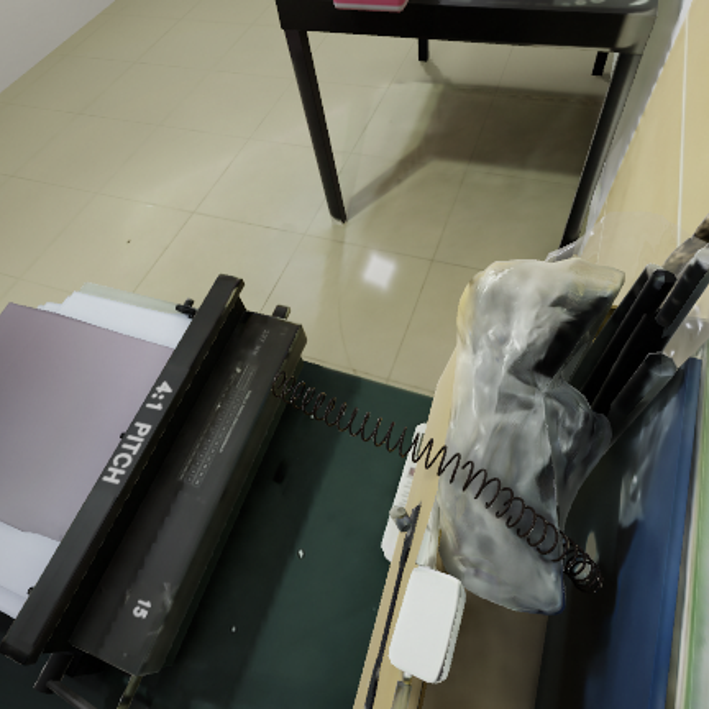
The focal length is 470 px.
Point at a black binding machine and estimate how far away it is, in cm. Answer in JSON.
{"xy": [156, 563], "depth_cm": 41.5}
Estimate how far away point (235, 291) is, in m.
0.51
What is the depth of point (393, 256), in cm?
166.6
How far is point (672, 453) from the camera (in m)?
0.23
